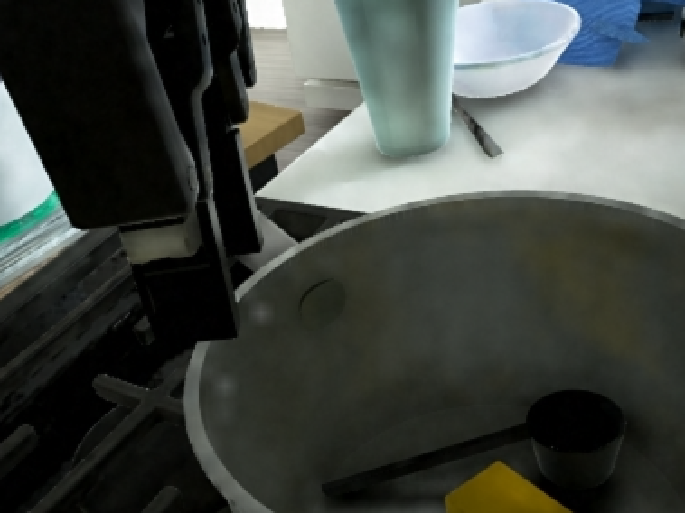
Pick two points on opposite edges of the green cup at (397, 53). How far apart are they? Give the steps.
Actual size ≈ 7.2 cm
Edges: (350, 53), (453, 53)
Size in pixels = 453 - 350 = 103 px
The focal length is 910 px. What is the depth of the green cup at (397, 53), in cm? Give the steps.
Distance = focal length × actual size / size in pixels = 910 × 7.2 / 103 = 63.6 cm
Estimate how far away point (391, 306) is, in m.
0.391
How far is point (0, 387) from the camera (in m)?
0.510
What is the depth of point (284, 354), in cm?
37.3
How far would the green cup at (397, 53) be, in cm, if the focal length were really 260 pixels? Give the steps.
Distance = focal length × actual size / size in pixels = 260 × 7.2 / 103 = 18.2 cm
